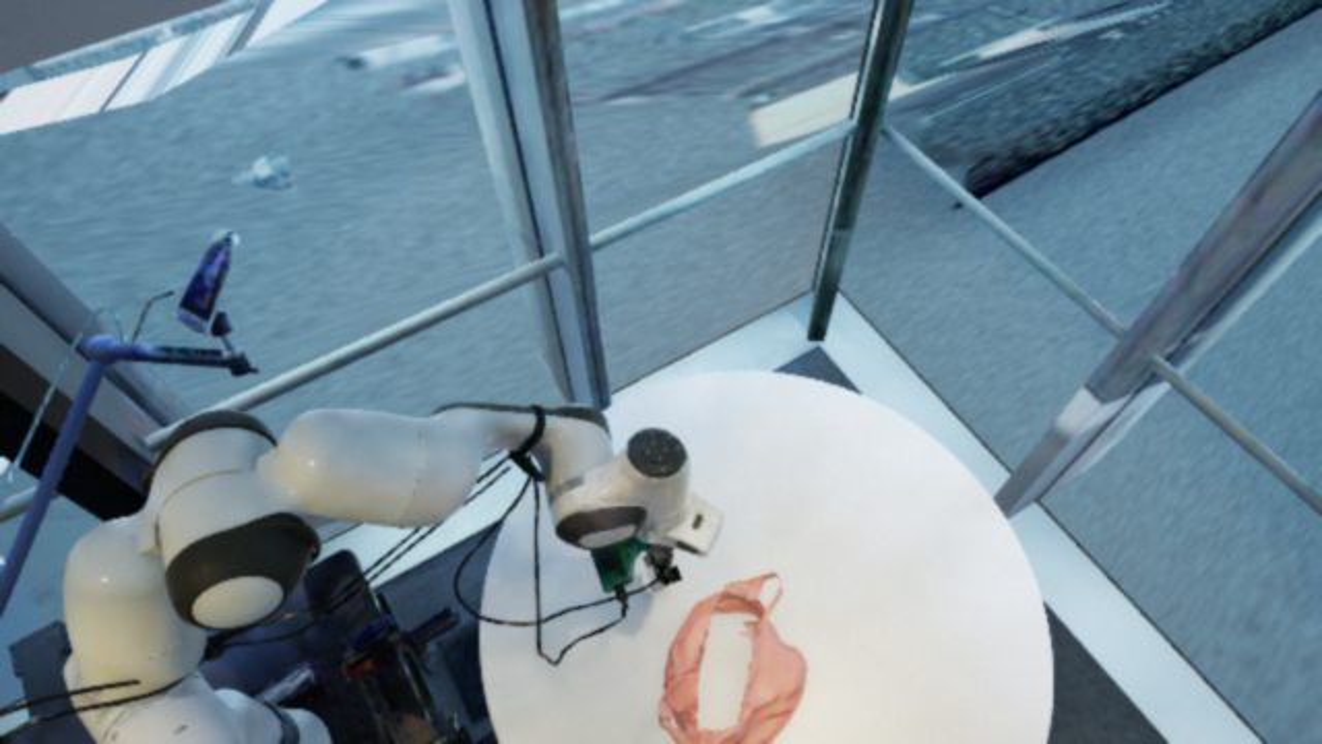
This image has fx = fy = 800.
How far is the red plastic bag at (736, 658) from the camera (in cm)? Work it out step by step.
True size ≈ 21.0 cm
Edge pixels: (667, 658), (803, 658)
Size in pixels = 803 − 667 = 136 px
Distance = focal length × true size / size in pixels = 800 × 21.0 / 136 = 123.5 cm
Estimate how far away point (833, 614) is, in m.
1.29
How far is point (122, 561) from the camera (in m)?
0.70
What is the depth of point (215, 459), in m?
0.72
